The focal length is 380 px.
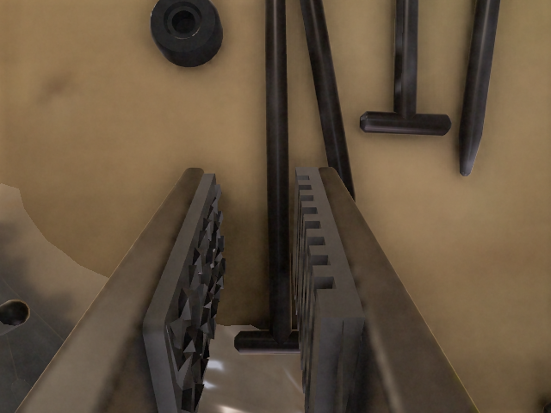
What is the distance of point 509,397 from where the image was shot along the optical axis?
8.1 cm

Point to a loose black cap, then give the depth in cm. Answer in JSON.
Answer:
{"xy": [173, 21], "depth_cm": 8.2}

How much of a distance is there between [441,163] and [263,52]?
48mm

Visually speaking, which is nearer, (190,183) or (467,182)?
(190,183)

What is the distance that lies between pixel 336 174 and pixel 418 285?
0.04 metres

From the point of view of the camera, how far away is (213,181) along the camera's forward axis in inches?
2.57

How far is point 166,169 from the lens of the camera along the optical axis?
86 millimetres

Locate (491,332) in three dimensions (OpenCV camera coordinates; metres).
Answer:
(0.047, 0.028, 0.082)

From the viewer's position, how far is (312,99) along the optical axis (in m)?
0.09

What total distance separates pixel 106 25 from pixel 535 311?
11.6 centimetres

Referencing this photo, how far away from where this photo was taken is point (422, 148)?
0.279ft

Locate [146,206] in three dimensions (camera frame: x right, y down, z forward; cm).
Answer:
(-2.9, 0.0, 8.5)

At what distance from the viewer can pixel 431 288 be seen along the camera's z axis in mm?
83

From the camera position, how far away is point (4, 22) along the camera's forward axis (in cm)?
8.8

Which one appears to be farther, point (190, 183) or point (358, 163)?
point (358, 163)

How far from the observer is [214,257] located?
2.64 inches
